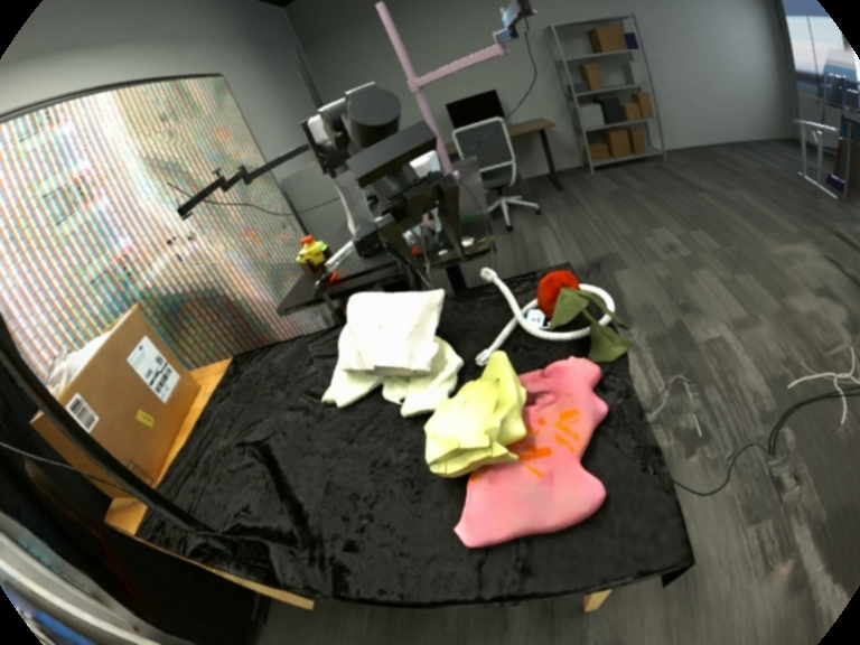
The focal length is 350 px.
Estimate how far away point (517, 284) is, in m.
0.688
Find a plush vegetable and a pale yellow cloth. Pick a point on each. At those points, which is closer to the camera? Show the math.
Plush vegetable: at (552, 298), depth ≈ 52.0 cm
Pale yellow cloth: at (475, 426), depth ≈ 35.8 cm
Compare the depths: 35.8 < 52.0
Closer: pale yellow cloth
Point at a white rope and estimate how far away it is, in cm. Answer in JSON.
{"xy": [487, 353], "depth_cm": 54.5}
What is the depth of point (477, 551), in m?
0.318
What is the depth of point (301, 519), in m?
0.420
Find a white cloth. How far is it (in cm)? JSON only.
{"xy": [389, 346], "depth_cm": 53.8}
